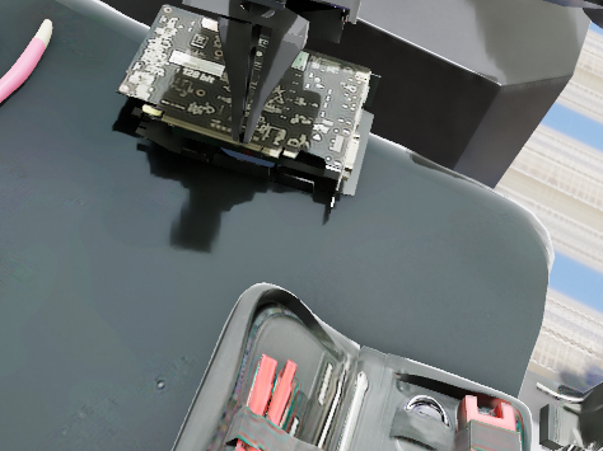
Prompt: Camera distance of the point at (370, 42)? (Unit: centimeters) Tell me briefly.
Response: 62.6 centimetres, roughly.

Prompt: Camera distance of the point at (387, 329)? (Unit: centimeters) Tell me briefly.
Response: 43.2 centimetres, roughly.

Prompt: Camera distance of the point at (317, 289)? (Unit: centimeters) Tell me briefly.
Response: 44.0 centimetres, roughly.

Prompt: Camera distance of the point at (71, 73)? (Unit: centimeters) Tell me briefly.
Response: 50.6 centimetres, roughly.

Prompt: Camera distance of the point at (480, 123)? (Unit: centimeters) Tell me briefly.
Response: 64.1 centimetres, roughly.

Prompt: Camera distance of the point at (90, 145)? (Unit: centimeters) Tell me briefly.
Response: 47.5 centimetres, roughly.

